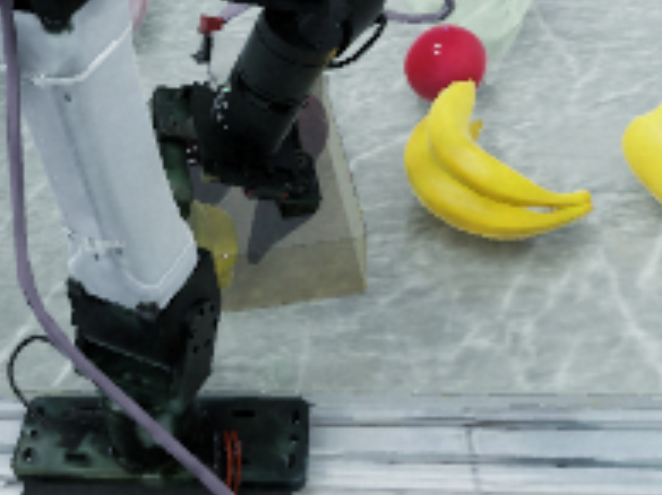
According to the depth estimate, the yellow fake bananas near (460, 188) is 79 cm from the camera.
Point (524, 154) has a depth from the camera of 91 cm.
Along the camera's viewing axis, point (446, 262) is 81 cm out.
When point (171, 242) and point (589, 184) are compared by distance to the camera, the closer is point (171, 242).
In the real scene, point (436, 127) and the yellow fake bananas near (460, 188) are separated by 6 cm, point to point.
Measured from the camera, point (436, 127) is 82 cm away.
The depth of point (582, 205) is 80 cm.
